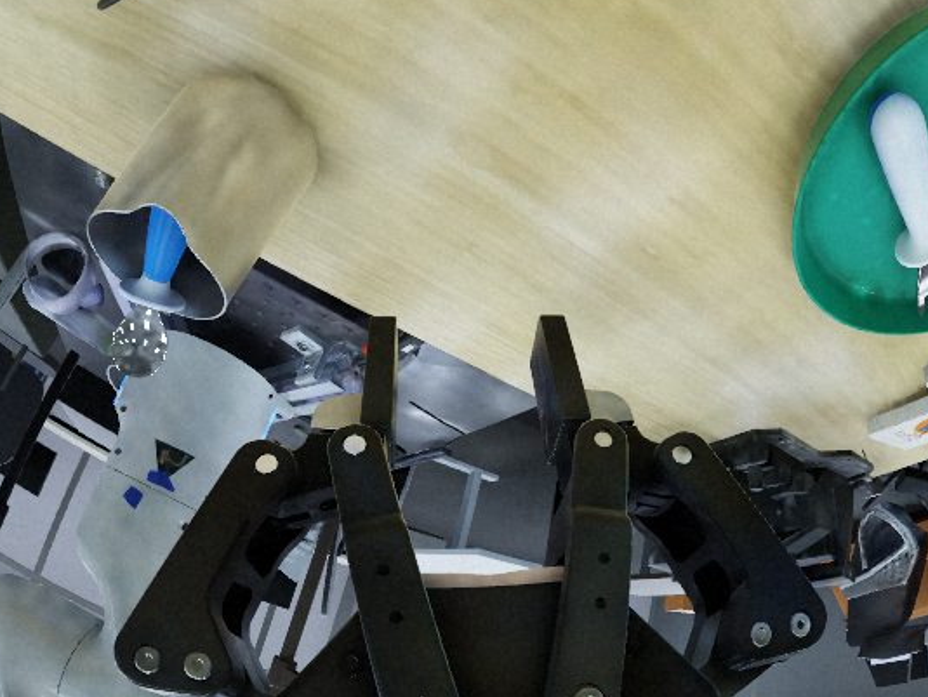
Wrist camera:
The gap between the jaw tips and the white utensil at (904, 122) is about 17.1cm.
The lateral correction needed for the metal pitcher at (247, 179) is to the left.
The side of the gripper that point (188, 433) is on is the left.
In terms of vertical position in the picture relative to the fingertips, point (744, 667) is further down.
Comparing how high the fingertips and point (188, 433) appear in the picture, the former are higher.
